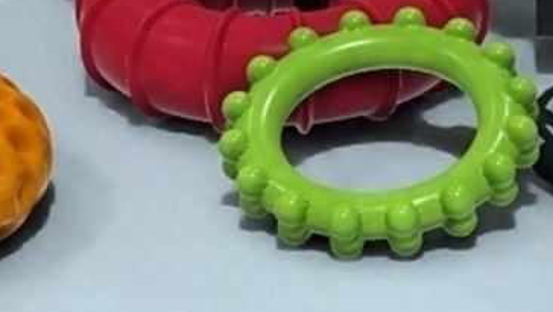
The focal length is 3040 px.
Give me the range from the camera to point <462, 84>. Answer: about 0.646 m
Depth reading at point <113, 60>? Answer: about 0.684 m
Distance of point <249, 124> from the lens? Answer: about 0.640 m
